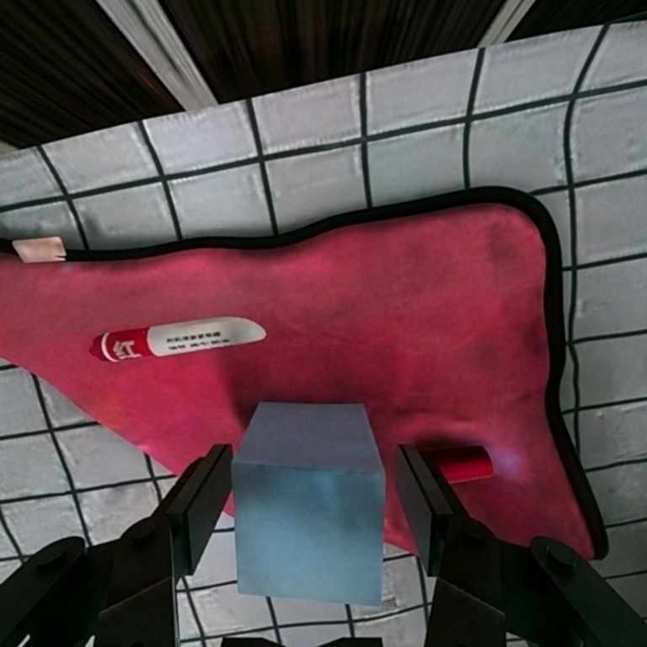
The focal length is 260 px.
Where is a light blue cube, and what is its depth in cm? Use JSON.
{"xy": [329, 542], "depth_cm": 8.8}
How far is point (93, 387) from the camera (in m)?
0.128
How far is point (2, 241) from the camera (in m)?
0.120
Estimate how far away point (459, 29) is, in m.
0.417
